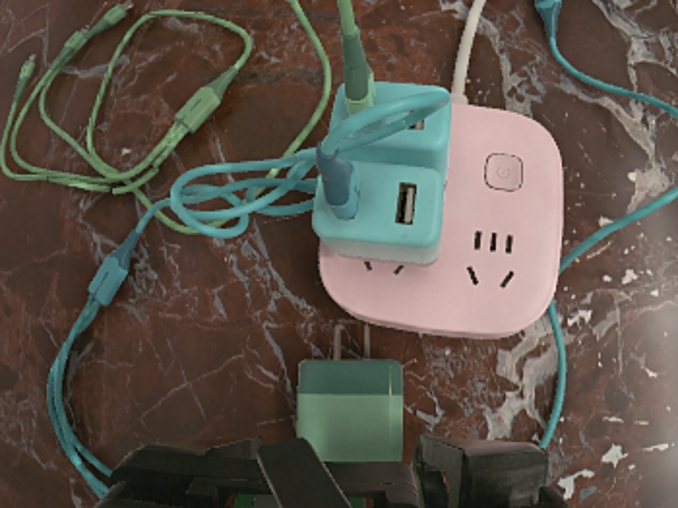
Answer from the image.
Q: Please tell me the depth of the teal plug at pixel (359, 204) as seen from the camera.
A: approx. 6.0 in
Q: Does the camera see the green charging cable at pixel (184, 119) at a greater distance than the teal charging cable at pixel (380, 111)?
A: yes
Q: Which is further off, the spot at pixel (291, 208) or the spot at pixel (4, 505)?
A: the spot at pixel (4, 505)
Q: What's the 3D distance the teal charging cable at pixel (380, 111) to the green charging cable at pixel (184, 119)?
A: approx. 6.9 in
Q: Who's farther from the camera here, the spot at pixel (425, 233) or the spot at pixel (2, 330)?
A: the spot at pixel (2, 330)
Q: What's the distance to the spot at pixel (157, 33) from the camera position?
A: approx. 11.4 in
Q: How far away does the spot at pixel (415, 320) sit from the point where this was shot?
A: approx. 7.4 in
